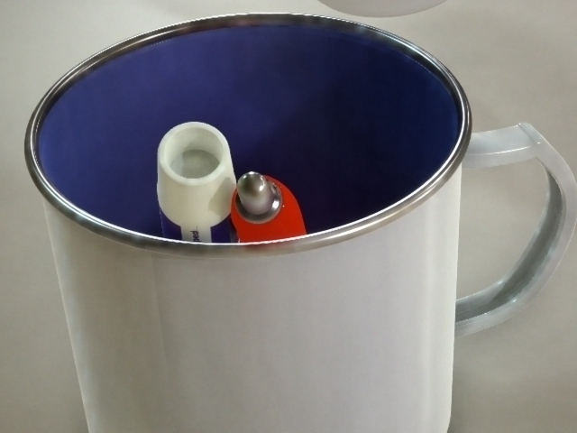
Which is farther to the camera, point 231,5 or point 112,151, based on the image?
point 231,5

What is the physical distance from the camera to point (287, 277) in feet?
1.487

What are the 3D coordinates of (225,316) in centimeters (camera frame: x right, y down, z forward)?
(-1.3, 2.1, 45.9)

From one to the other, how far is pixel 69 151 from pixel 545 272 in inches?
4.67

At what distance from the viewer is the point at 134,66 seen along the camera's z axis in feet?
1.707

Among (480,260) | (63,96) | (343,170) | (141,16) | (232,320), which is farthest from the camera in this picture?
(141,16)

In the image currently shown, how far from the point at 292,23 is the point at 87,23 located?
0.196 meters

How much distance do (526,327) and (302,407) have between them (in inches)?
4.19

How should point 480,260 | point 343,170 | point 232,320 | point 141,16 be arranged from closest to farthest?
point 232,320 → point 343,170 → point 480,260 → point 141,16

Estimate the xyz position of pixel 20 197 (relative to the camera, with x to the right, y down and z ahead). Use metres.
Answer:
(-0.076, -0.005, 0.626)

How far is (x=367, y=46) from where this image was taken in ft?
1.698

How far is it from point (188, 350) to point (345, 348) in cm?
3.3

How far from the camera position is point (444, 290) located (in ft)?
1.603

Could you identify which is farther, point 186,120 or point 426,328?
point 186,120

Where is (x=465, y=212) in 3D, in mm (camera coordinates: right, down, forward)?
(49, -1, 608)

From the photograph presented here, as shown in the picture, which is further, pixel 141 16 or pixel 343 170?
pixel 141 16

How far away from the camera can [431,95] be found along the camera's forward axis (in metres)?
0.505

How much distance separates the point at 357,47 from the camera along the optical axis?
520mm

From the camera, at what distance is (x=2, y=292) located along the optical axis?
58.9 cm

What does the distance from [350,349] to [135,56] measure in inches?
3.76

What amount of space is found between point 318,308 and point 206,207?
37 mm

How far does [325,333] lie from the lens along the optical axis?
465 mm

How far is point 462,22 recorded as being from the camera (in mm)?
695
